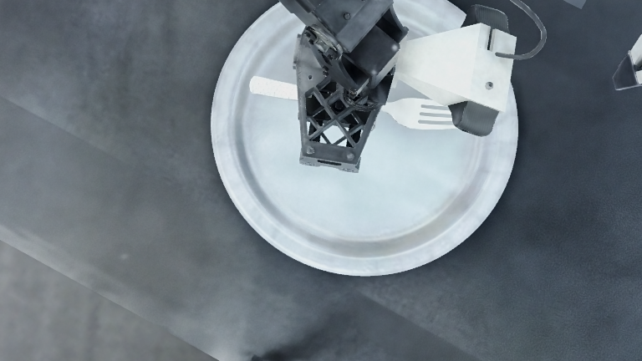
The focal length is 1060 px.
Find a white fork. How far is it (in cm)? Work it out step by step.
Pixel: (402, 107)
Edges: (419, 98), (419, 129)
Size in pixels = 129 − 98 = 31 px
Actual size ≈ 2.7 cm
Distance = focal length × actual size ÷ size in pixels = 1060 × 2.7 ÷ 31 = 92.3 cm
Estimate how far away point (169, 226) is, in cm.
92.2
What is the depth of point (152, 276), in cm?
91.4
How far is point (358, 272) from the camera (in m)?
0.895
